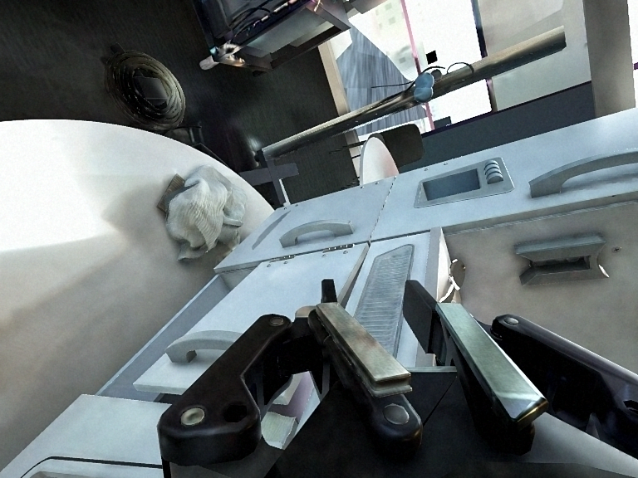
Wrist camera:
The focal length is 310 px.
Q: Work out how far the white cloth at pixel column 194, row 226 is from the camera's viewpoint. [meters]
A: It's about 0.556 meters away.
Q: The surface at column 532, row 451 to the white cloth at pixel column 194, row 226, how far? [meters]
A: roughly 0.561 meters
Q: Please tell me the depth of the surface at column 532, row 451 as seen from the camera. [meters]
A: Close to 0.069 meters.
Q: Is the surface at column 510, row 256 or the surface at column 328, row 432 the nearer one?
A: I'd say the surface at column 328, row 432.
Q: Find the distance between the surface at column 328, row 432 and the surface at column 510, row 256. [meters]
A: approx 0.351 meters
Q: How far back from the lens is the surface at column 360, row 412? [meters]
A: Roughly 0.075 meters from the viewpoint.
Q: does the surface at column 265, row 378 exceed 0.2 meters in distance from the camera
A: No.
